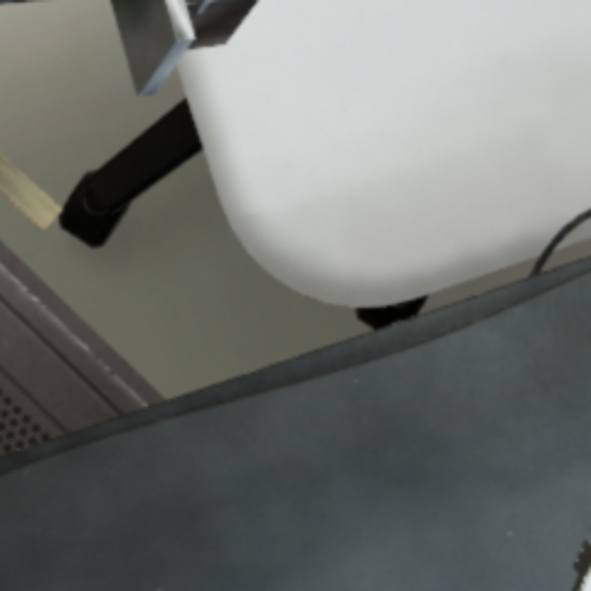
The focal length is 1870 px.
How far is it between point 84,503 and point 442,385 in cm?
17.6

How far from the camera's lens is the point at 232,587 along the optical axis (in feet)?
2.790

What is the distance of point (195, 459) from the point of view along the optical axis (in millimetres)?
857

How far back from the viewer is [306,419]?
0.869 m

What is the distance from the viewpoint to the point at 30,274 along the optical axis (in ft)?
3.427

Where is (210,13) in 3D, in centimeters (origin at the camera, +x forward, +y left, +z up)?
(69.0, 3.1, 10.4)

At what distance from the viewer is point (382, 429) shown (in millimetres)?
874

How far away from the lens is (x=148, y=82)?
0.697m

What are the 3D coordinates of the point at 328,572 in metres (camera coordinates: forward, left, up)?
(0.859, -0.015, -0.126)

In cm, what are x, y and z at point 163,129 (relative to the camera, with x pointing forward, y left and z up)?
(155.9, 11.0, 13.9)

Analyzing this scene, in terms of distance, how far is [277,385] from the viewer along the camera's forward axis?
2.856 feet

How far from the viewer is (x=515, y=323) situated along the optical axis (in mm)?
893

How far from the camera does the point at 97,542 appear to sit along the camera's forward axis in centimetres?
84.4
